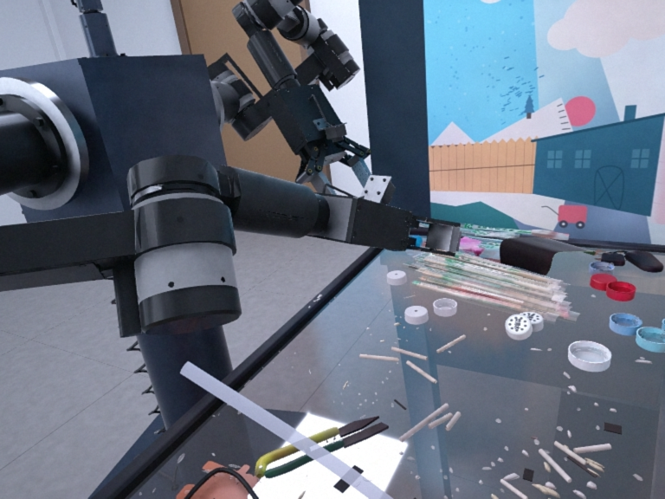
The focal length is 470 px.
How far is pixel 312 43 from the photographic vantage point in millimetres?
1049

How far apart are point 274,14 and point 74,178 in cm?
38.9

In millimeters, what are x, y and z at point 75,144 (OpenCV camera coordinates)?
(-313, -128, 567)

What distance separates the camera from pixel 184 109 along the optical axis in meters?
0.772

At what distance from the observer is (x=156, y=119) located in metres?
0.704

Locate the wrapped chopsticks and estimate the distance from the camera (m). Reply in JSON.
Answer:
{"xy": [475, 271], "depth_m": 0.680}

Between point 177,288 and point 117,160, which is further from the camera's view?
point 117,160

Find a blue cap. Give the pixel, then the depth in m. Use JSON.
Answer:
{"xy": [631, 320], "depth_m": 0.542}

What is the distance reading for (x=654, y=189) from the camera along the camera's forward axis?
69.8 cm

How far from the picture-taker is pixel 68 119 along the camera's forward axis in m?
0.561

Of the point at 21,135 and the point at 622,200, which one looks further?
the point at 622,200

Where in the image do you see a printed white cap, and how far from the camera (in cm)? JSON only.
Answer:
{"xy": [520, 327], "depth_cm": 53.8}

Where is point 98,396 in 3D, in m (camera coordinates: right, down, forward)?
(-0.936, 0.586, 1.858)

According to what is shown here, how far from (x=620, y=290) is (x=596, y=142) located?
0.242m

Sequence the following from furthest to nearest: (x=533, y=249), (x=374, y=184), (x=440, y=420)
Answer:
(x=533, y=249) > (x=374, y=184) > (x=440, y=420)

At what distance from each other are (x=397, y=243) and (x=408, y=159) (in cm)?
46.2

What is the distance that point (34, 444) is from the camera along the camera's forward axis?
1.640 m

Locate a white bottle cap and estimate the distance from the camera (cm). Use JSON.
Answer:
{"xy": [446, 305], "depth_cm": 62.9}

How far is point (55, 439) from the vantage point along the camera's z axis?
1.652 metres

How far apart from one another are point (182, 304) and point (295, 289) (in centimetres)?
228.7

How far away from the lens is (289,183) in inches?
14.79
